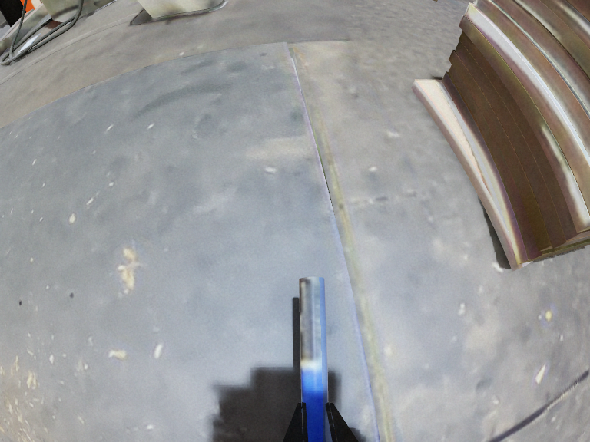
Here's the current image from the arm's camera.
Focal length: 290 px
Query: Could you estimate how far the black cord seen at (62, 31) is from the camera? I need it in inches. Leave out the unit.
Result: 11.9
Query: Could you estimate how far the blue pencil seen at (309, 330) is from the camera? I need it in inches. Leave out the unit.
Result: 3.2
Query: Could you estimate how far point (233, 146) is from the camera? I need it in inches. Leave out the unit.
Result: 6.9
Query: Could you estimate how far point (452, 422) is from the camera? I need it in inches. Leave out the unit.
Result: 4.8
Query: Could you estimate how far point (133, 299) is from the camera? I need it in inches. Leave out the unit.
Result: 5.4
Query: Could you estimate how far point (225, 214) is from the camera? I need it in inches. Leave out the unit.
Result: 6.2
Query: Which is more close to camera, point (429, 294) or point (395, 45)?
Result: point (429, 294)
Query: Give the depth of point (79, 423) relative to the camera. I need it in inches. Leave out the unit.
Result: 4.1
